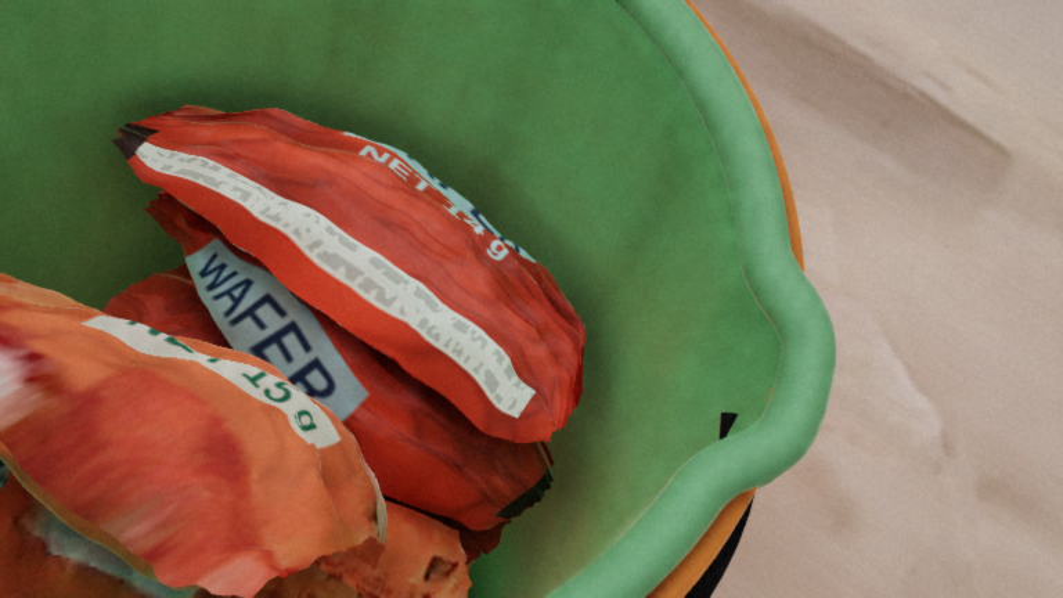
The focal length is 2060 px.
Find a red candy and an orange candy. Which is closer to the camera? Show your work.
Red candy: pixel (291, 208), depth ~ 35.2 cm
Orange candy: pixel (100, 424), depth ~ 30.7 cm
Comparison: 30.7 < 35.2
Answer: orange candy
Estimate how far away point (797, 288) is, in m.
0.301
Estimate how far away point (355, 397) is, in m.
0.358
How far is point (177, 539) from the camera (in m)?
0.298
